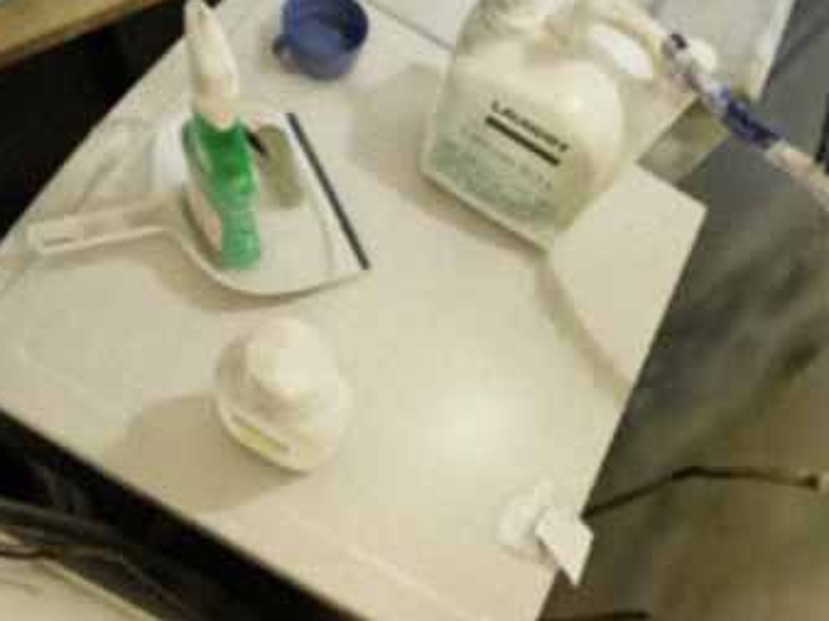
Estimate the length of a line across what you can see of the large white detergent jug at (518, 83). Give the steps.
Physical size ≈ 22.5 cm
Endpoints: (454, 43), (637, 158)
Apparent size = √((637 - 454)² + (158 - 43)²) = 216 px
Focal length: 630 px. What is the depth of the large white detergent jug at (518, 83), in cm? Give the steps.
Depth = focal length × physical size / apparent size = 630 × 22.5 / 216 = 65.6 cm
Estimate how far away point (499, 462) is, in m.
0.701
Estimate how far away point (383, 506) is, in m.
0.664
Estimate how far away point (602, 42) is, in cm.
61.3
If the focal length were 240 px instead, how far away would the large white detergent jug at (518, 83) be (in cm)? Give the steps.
Depth = focal length × physical size / apparent size = 240 × 22.5 / 216 = 25.0 cm
